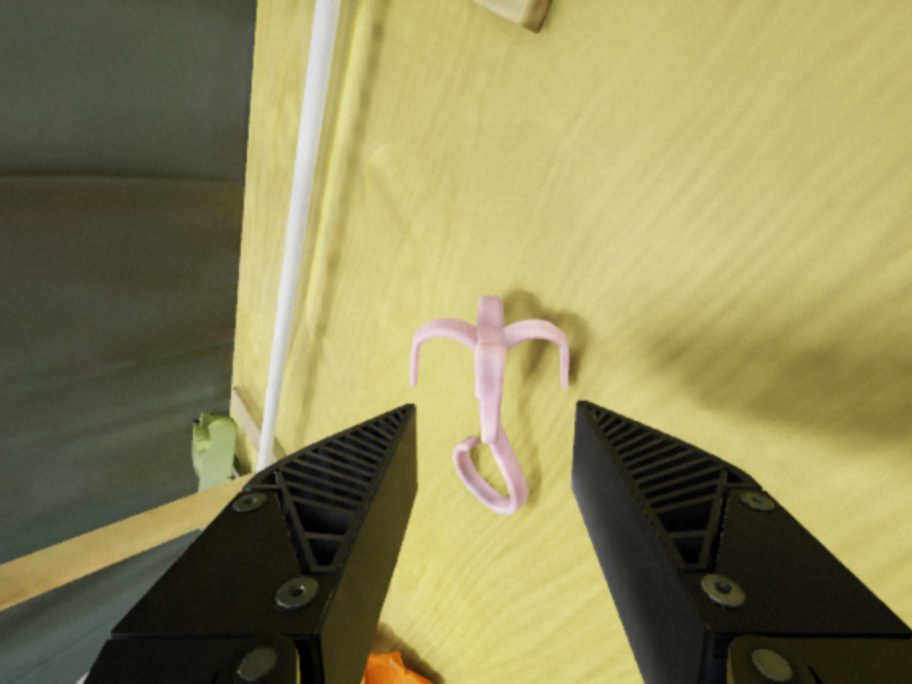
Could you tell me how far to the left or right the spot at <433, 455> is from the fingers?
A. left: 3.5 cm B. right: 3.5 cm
A.
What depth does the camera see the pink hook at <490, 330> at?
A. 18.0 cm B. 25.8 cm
A.
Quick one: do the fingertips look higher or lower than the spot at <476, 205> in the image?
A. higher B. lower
B.
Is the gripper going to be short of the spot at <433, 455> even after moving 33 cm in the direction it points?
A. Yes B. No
B.
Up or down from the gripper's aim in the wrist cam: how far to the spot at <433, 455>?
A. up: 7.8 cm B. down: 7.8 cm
B.
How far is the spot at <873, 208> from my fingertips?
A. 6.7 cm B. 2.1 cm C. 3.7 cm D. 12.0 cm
D.
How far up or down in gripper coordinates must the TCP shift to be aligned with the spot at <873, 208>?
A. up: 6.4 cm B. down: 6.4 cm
A.
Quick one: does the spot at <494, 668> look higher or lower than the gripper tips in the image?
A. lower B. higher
A.
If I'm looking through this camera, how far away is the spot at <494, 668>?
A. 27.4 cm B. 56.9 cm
A.
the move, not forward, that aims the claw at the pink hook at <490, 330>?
Left: 0.1 cm and up: 1.9 cm.
